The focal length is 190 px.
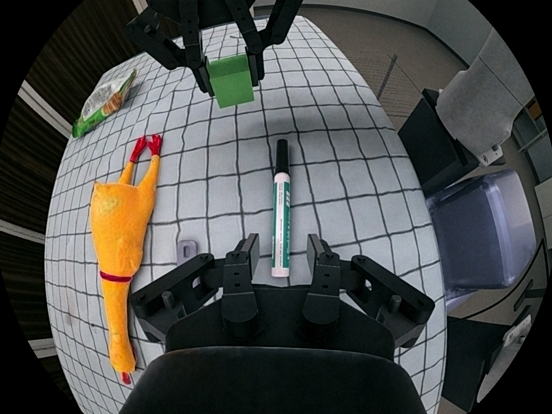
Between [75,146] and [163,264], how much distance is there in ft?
1.37

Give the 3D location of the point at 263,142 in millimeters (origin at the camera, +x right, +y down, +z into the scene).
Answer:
(-15, -79, 228)

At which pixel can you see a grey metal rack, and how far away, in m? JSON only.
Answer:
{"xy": [379, 95], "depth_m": 0.744}

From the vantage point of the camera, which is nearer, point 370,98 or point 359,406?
point 359,406

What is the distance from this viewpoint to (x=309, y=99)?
25.0cm

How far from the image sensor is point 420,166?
0.32 m

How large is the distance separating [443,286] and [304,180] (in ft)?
0.73

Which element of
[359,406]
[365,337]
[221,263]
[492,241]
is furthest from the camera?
[492,241]

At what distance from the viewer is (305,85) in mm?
262

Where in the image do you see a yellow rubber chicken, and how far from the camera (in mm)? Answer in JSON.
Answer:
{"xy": [117, 262], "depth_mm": 152}

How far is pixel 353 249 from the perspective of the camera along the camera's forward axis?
18.5 cm

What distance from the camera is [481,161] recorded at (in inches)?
7.68

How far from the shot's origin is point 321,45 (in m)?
0.30

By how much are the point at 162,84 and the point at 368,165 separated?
15.73 inches

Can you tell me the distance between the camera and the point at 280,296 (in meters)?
0.08

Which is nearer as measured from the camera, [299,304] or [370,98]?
[299,304]

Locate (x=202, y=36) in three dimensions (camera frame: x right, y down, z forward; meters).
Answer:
(-0.196, -0.456, 0.353)

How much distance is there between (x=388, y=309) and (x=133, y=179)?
0.30 metres

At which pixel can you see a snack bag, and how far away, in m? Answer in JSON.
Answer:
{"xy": [105, 97], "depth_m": 0.254}

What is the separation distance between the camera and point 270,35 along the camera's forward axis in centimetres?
10.9

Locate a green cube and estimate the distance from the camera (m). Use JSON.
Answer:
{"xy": [227, 70], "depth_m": 0.135}

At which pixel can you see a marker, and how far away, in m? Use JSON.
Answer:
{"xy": [282, 189], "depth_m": 0.191}
